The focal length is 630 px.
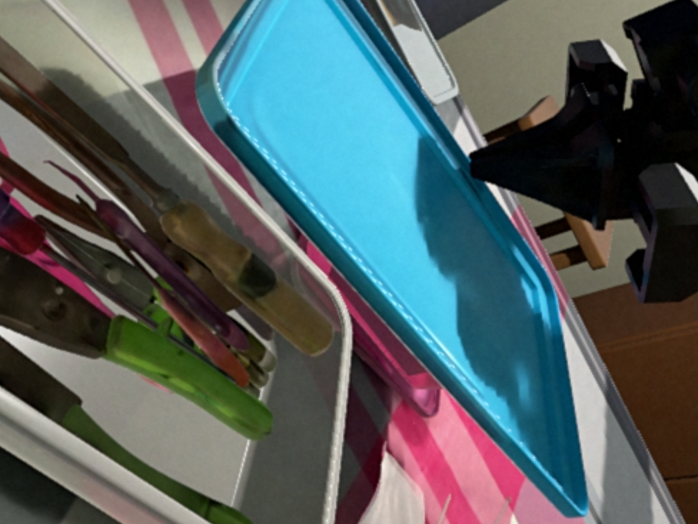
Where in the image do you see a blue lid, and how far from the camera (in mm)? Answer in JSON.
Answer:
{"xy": [301, 55], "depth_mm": 267}

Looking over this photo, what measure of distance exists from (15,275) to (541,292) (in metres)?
0.34

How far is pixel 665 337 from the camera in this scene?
1950mm

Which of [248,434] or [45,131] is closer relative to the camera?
[45,131]

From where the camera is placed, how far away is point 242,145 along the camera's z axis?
0.634 ft

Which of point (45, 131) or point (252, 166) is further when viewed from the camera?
point (45, 131)

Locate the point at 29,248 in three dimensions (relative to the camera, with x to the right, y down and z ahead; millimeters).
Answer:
(-133, -6, 246)

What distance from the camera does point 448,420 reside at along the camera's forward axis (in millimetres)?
545

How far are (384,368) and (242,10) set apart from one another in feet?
1.03

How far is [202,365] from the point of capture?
29.9 cm

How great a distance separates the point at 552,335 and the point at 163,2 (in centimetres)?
34.2

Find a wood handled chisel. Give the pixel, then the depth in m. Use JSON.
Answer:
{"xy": [266, 292], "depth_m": 0.329}

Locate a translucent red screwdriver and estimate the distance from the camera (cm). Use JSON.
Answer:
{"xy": [236, 368], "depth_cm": 32.7}

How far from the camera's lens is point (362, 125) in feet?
0.98

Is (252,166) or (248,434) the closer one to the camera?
(252,166)

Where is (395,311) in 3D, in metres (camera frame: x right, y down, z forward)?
(0.015, 0.017, 0.242)

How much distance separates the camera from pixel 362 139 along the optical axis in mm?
293

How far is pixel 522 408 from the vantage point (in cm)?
35.2

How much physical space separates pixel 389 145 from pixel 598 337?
1941mm

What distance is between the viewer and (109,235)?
0.917 ft
